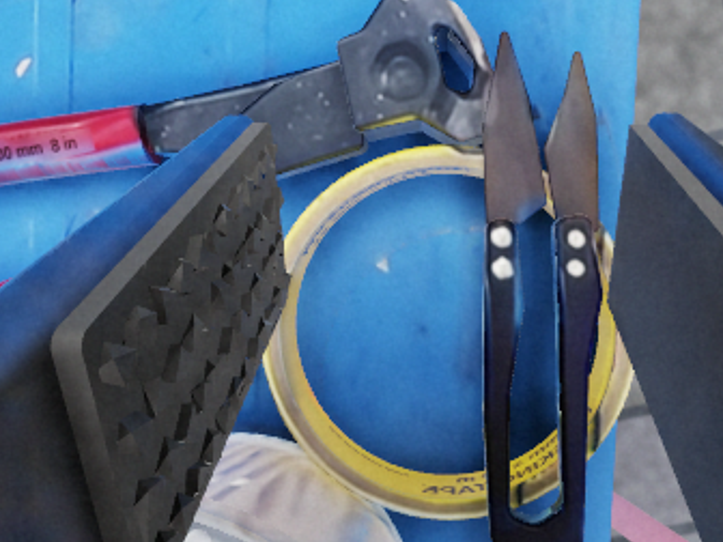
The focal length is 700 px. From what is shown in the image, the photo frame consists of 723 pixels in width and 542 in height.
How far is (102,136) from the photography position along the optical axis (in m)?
0.172

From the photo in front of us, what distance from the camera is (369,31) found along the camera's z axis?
156 mm

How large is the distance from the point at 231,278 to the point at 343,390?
0.119 meters

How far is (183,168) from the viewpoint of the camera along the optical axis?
2.69 inches

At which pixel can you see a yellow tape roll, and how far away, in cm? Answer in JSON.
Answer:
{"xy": [282, 353], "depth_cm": 16.8}

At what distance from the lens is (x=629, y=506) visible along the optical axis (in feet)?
1.269

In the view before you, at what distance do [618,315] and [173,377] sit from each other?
0.055m

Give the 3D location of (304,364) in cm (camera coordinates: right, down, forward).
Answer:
(-1.5, 2.5, 18.5)

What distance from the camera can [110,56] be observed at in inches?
7.40

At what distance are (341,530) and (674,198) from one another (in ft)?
0.347

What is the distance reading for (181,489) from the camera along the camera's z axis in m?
0.060

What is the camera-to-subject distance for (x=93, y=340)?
0.146 feet

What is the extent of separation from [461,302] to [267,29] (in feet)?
0.286

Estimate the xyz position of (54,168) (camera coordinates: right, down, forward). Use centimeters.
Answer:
(-7.5, -2.5, 17.6)

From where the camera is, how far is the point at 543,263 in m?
0.177
